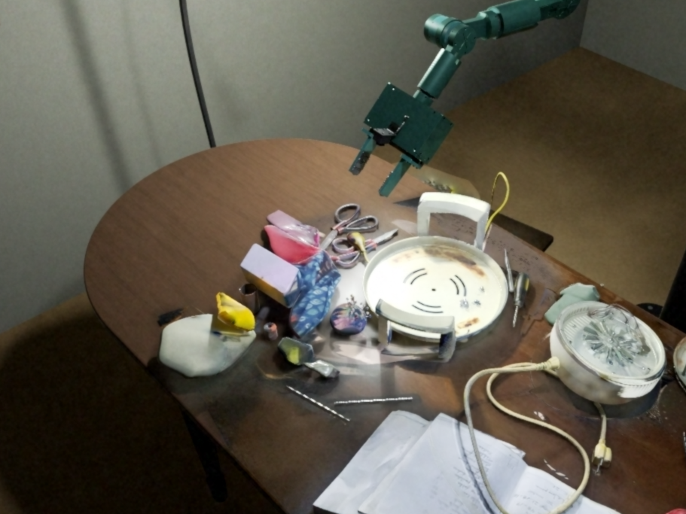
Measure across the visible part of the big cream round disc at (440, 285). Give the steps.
Real size: about 29.1 cm
Edge pixels: (368, 264), (505, 304)
Apparent size = sqrt((505 - 368)^2 + (304 - 264)^2) = 143 px
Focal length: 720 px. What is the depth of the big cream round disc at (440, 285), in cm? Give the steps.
Distance = focal length * real size / apparent size = 720 * 29.1 / 143 = 146.5 cm
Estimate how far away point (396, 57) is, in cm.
301.0
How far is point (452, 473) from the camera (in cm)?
114.4
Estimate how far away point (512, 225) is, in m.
2.135
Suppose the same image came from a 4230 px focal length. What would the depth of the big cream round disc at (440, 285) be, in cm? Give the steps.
Distance = focal length * real size / apparent size = 4230 * 29.1 / 143 = 860.8 cm
